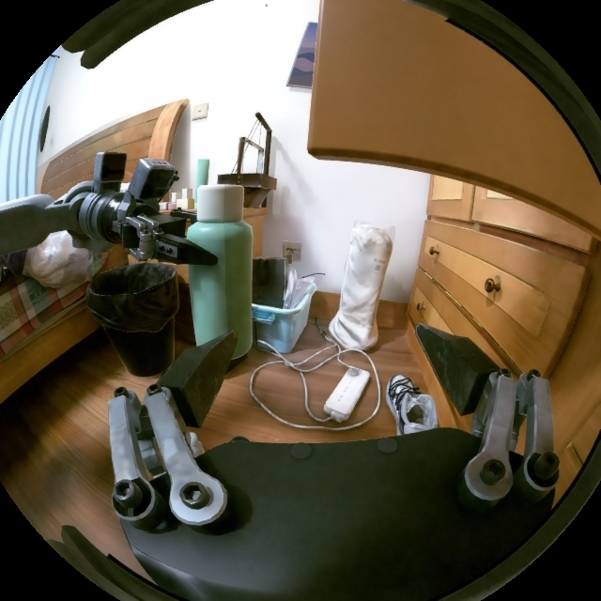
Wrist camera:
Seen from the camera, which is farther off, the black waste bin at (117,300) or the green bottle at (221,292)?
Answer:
The black waste bin.
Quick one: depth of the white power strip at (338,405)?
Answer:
It's about 577 mm away.
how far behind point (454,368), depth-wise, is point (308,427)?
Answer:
Something like 435 mm.
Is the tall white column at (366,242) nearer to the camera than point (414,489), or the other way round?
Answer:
That would be point (414,489).
